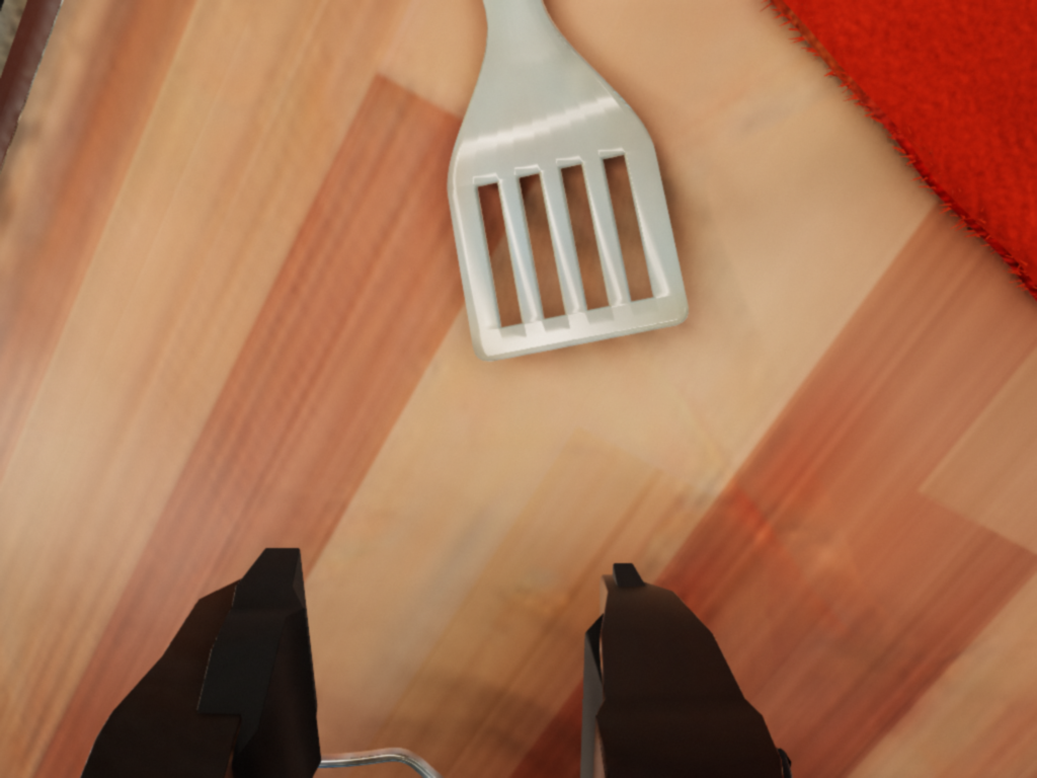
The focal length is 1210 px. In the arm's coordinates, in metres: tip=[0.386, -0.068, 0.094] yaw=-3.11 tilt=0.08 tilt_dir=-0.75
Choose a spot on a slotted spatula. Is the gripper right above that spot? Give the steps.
Slotted spatula: at (524, 102)
Where the gripper would land: (496, 382)
Gap right in the image: about 0.006 m
Gap up in the image: about 0.050 m
Image right, in the arm's axes = (cos(yaw), sin(yaw)) = (cos(-3.11), sin(-3.11)) = (-1.000, -0.032)
Image up, in the arm's axes = (-sin(yaw), cos(yaw)) = (0.032, -1.000)
Move = gap right * image right + gap up * image up = 0.006 * (-1.000, -0.032) + 0.050 * (0.032, -1.000) = (-0.004, -0.050) m
New position = tip + move = (0.386, -0.068) + (-0.004, -0.050) = (0.382, -0.118) m
Distance to move = sqrt((-0.004)^2 + (-0.050)^2) = 0.050 m
Lined up (within 0.02 m)? 0.050 >= 0.02, so no
